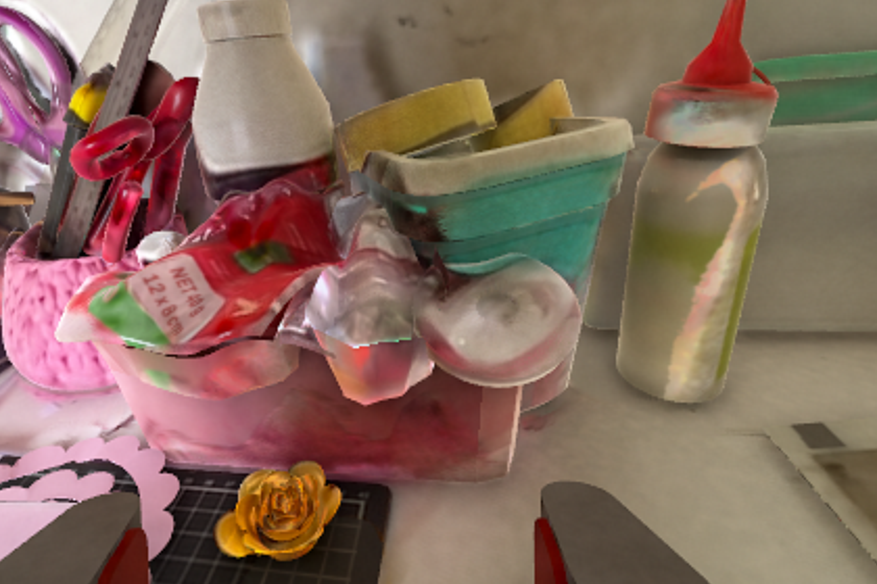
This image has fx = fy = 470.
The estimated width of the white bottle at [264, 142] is 61 millimeters.
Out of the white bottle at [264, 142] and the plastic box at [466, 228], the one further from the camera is the white bottle.
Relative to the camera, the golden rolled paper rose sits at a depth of 185 millimeters.
